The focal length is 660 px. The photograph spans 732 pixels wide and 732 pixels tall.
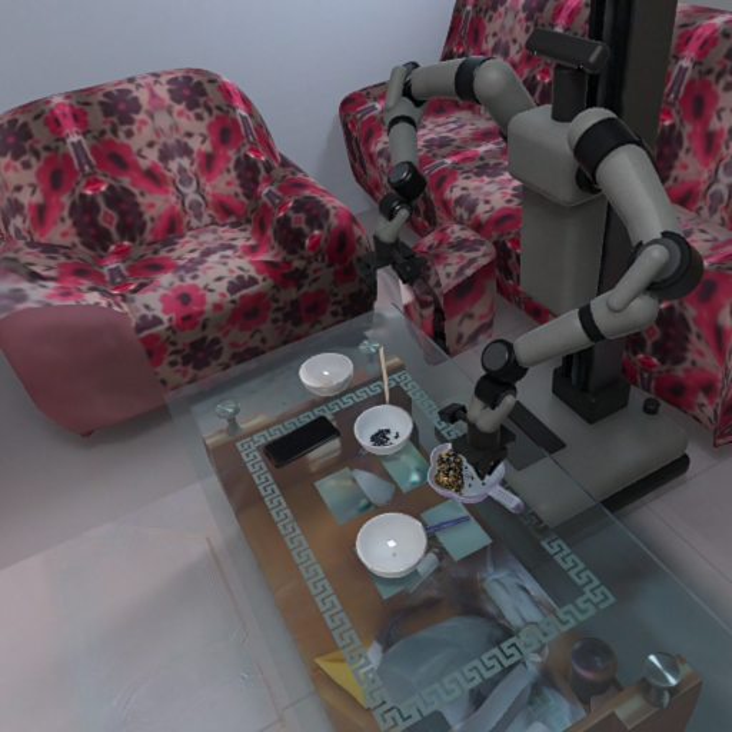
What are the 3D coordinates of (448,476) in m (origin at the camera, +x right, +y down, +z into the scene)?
(0.160, 0.215, 1.290)

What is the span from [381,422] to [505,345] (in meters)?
0.41

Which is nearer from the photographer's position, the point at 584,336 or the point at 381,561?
the point at 584,336

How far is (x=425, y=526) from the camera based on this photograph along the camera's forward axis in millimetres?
1215

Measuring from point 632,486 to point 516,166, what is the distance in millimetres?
851

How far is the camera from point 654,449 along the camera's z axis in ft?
5.30

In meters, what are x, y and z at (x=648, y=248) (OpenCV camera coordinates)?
(0.392, -0.164, 0.924)

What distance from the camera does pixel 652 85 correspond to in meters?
1.21

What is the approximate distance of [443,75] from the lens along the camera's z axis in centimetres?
135.1

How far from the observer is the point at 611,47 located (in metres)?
1.18

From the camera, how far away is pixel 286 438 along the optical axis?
1.42m

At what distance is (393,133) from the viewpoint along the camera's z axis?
1.40 m

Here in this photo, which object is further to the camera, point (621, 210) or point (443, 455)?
point (443, 455)

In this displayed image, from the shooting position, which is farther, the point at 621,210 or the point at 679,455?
the point at 679,455

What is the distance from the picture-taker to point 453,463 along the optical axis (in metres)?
1.32

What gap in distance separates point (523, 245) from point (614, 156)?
43.9 centimetres

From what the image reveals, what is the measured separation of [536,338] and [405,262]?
1.338 ft
